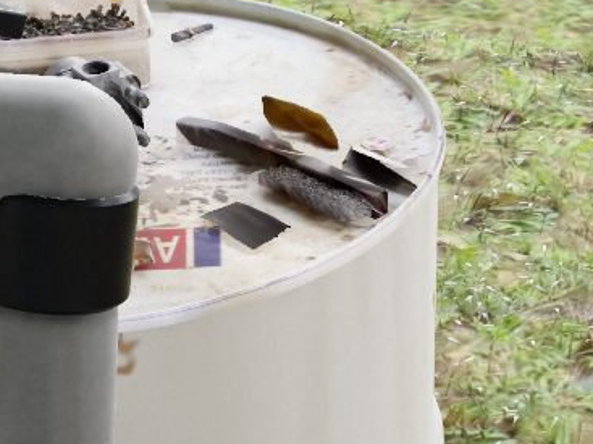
The camera is separated from the large brush at 267,154 by 2.30 metres.
Point 118,191 lies at roughly 1.48 metres from the camera.
Measured from the camera, the yellow-brown curved scrap at 291,121 is 2.34 metres away.
Checking point 109,362 against point 73,42, the one with less depth is point 109,362.
